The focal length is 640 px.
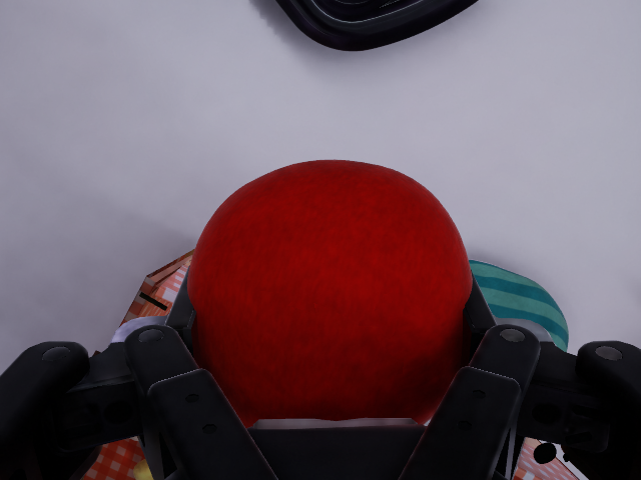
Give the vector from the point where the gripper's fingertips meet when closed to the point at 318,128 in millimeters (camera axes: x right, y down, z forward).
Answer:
(-4, -71, 146)

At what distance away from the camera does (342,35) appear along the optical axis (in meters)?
0.28

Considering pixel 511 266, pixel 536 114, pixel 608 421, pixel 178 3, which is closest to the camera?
pixel 608 421

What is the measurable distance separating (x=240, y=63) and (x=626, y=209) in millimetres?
224

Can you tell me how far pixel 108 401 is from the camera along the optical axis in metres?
0.13

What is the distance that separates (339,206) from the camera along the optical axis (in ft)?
0.48

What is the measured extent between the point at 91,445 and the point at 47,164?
244 mm

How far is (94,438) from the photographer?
0.447 ft

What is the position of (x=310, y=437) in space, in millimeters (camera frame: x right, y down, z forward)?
(-2, 35, 113)

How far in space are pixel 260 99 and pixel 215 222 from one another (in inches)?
7.31

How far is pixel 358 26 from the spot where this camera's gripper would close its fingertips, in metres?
0.14

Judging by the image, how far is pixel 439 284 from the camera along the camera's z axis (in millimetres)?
149

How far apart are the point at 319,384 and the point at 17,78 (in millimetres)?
266

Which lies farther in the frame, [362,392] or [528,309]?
[528,309]

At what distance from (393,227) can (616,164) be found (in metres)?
0.25

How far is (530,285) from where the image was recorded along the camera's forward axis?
1.130 feet

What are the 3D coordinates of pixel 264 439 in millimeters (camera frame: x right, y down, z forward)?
(-10, 35, 112)

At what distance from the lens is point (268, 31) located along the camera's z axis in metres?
0.32

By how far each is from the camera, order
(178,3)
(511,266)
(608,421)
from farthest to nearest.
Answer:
(511,266) → (178,3) → (608,421)

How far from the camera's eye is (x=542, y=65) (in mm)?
322

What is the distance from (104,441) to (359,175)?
8.3 centimetres

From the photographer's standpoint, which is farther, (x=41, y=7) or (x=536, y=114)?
(x=536, y=114)

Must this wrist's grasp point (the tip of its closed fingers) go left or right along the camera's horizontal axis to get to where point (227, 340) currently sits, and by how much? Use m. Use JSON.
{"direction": "left", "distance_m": 0.024}

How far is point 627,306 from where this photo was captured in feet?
1.26

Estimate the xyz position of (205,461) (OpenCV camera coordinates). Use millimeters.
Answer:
(-18, 34, 99)

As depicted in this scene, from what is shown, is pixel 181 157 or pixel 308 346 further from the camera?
pixel 181 157

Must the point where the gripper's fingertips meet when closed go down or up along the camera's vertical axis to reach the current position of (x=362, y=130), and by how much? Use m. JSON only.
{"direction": "up", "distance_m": 0.070}
